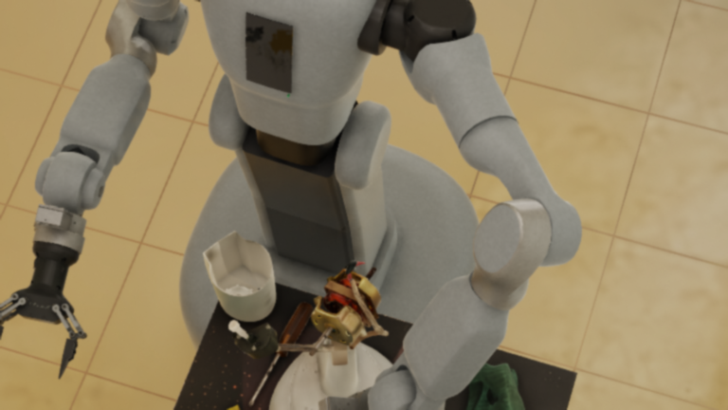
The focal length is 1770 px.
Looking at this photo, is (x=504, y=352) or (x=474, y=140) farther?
(x=504, y=352)

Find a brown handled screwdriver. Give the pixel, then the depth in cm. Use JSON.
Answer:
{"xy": [300, 313], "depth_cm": 283.7}

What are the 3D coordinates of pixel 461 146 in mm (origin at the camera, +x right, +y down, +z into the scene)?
(130, -78, 2371)

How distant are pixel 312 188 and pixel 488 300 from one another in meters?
0.644

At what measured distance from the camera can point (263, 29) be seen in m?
2.464

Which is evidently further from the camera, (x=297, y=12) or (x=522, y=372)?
(x=522, y=372)

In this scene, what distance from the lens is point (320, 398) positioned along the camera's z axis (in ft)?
9.010

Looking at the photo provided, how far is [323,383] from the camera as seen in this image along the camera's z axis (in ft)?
8.971

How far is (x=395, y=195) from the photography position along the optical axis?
3499mm

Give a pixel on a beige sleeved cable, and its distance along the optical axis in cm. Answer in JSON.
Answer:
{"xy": [376, 331], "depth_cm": 250.2}

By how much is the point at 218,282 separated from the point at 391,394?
511 mm

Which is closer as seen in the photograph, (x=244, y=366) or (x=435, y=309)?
(x=435, y=309)

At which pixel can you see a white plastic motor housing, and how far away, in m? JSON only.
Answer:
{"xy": [228, 270], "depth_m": 2.878}

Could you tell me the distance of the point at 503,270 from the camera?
2261mm

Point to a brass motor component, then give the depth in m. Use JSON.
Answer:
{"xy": [363, 285], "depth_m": 2.512}

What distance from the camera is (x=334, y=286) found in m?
2.524

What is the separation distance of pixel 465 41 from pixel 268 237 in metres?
0.991

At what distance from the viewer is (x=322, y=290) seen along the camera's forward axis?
3.324 m

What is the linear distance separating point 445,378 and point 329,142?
1.794 feet

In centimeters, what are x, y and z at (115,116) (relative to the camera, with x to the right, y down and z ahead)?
(-38.2, -13.6, 271.5)

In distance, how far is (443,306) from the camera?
2.390 m
